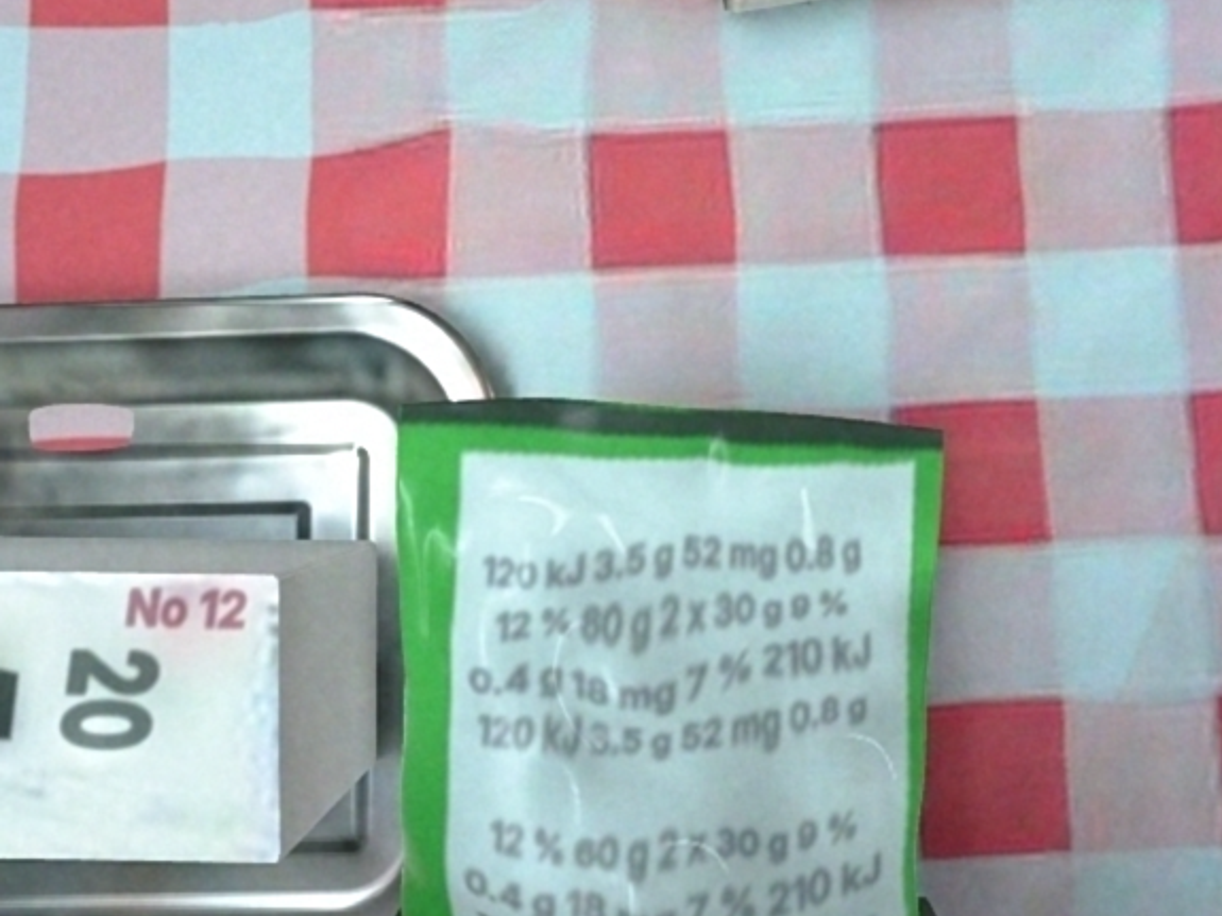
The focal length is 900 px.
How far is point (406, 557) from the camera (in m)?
0.15
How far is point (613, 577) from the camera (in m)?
0.14
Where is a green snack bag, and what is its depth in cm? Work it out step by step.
Pixel: (657, 772)
Opposite edges: (403, 721), (926, 721)
Size in pixels = 926 - 403 = 523 px
Real size ≈ 8.4 cm
Distance = focal length × real size / size in pixels = 900 × 8.4 / 523 = 14.5 cm
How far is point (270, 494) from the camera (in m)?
0.24
